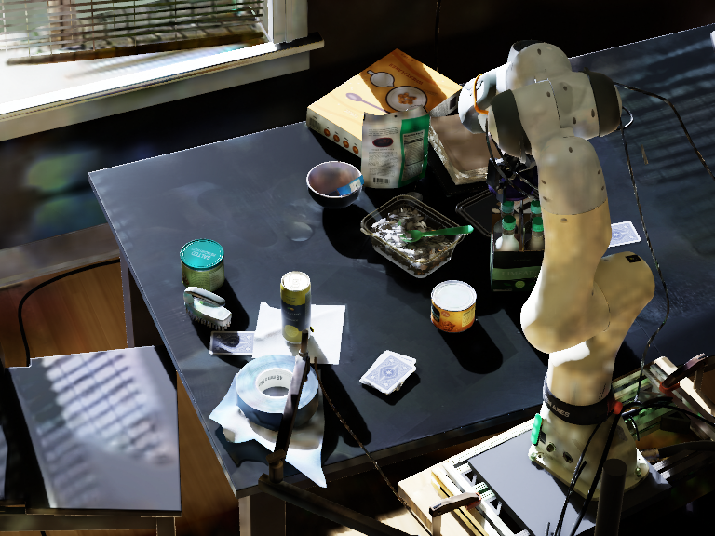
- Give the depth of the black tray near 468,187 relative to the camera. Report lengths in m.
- Approx. 4.48 m.
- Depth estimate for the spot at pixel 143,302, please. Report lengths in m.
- Approx. 4.70 m.
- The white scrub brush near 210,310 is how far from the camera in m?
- Approx. 4.22 m.
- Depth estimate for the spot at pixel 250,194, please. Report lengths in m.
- Approx. 4.52 m.
